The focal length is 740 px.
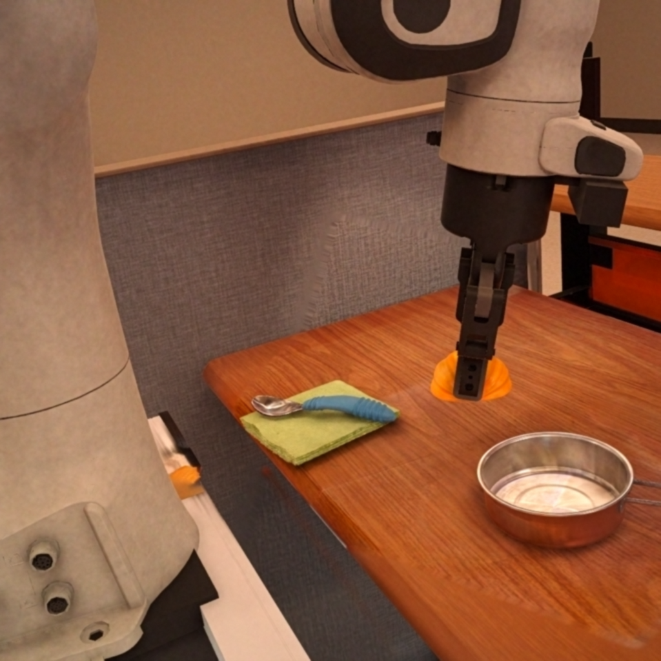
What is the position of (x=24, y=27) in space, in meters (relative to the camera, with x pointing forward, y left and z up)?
(0.290, 0.119, 0.118)

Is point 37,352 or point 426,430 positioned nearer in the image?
point 37,352

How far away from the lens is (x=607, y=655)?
38.4 cm

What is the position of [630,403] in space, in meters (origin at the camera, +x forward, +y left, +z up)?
(0.618, -0.249, -0.060)

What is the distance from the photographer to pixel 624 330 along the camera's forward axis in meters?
0.752

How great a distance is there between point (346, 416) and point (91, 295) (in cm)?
28.8

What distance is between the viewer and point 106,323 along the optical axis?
1.401 ft

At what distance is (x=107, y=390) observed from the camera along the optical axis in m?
0.429

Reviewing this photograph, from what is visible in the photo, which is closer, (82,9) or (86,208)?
(82,9)

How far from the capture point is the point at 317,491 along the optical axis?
56.5 cm

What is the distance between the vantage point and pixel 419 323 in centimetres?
84.8

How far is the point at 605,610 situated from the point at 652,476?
14.1 cm

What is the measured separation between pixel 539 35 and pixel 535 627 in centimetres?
34.1

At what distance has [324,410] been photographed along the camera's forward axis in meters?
0.663

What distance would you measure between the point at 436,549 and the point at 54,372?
10.21 inches

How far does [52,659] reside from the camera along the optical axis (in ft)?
1.353

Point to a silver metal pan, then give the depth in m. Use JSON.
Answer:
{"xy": [584, 490], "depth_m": 0.515}

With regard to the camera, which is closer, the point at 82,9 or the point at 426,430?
the point at 82,9

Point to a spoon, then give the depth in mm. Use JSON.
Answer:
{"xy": [368, 405], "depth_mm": 622}
